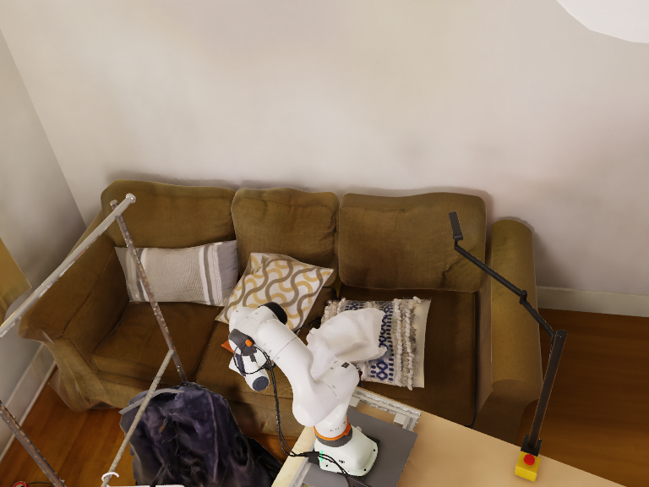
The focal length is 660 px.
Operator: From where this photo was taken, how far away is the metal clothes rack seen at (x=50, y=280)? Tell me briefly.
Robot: Estimated at 182 cm.
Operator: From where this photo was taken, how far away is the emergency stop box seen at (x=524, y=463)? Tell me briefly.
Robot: Estimated at 222 cm.
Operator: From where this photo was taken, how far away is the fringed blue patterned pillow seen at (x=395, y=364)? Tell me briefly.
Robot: Estimated at 281 cm.
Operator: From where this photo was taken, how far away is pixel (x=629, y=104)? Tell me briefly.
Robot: Estimated at 277 cm.
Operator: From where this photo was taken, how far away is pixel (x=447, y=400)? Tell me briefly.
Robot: Estimated at 280 cm.
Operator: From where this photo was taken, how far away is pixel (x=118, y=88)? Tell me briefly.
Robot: Estimated at 318 cm.
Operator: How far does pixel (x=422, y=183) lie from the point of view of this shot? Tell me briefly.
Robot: Around 326 cm.
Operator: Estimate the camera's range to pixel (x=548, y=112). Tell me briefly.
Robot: Depth: 287 cm.
